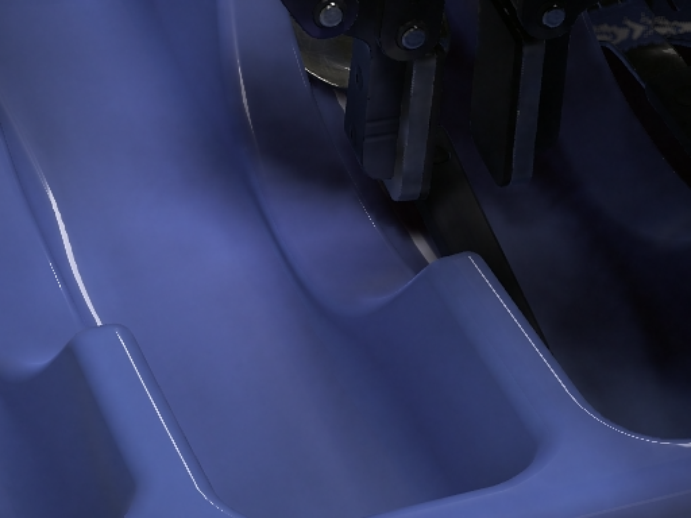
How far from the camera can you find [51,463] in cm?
47.8

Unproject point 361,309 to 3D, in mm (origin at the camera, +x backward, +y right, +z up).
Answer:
(-515, 3, -10)

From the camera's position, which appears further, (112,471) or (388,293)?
(388,293)

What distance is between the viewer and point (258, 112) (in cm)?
56.8

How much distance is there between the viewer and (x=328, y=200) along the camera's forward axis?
0.558 m

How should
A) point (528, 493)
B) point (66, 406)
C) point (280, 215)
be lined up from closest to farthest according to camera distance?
point (528, 493)
point (66, 406)
point (280, 215)

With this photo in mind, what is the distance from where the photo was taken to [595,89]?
0.589 m

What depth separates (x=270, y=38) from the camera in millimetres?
573

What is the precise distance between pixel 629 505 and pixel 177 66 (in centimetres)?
19.6

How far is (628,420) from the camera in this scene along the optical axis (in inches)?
20.41

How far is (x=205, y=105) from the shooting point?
57.9 centimetres

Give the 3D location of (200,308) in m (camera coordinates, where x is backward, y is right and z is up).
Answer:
(-0.537, -0.029, -0.010)

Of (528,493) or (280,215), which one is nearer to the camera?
(528,493)

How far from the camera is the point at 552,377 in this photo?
1.501 ft

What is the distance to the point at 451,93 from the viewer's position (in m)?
0.602

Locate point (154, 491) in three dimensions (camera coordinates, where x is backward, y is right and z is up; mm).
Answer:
(-430, -31, -38)

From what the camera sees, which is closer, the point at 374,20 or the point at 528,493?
the point at 528,493

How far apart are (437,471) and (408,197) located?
79 millimetres

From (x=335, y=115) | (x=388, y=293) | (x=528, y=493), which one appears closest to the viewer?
(x=528, y=493)

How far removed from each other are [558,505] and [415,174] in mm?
127

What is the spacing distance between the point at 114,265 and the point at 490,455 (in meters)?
0.114

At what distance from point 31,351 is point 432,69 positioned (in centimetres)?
9.7
